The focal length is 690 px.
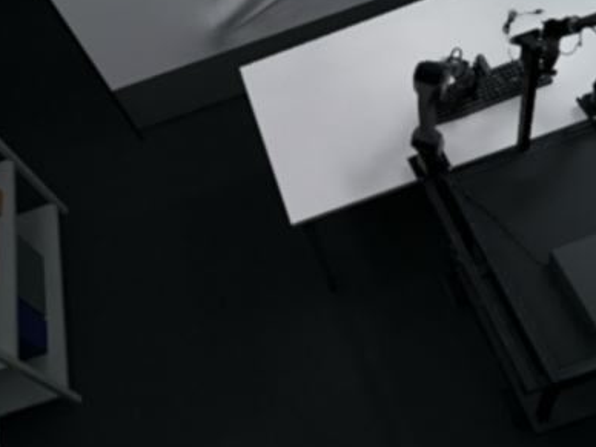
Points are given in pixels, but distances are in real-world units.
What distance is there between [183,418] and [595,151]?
1.897 meters

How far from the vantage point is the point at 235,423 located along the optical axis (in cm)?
290.4

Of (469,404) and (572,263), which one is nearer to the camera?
(572,263)

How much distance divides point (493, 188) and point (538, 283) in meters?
0.348

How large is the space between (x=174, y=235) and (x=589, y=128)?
1.913 metres

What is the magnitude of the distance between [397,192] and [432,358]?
2.551ft

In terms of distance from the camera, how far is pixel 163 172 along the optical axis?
356.6 cm

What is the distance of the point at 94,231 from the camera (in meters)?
3.480

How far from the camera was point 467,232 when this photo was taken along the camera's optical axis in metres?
2.435

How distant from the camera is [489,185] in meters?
2.332

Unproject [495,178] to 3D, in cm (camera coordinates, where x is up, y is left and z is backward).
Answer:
(15.2, -65.1, -233.8)

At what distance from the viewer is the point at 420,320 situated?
9.687 feet

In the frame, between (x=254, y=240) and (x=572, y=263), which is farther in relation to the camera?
(x=254, y=240)

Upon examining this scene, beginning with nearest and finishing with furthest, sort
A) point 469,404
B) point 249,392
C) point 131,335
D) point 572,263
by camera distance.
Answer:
1. point 572,263
2. point 469,404
3. point 249,392
4. point 131,335

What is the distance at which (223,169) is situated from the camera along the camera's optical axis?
350.0cm

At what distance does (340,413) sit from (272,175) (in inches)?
46.36

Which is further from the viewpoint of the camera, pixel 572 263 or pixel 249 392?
pixel 249 392

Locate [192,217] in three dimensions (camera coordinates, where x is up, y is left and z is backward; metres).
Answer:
(0.033, 0.523, -3.403)

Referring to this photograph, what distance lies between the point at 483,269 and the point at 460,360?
748mm

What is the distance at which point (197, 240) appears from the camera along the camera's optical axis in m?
3.337

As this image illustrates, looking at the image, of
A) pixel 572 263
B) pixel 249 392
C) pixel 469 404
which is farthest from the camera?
pixel 249 392

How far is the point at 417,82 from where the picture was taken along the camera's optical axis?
2.039 m

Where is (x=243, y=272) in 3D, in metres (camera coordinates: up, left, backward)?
(-0.221, 0.255, -3.210)
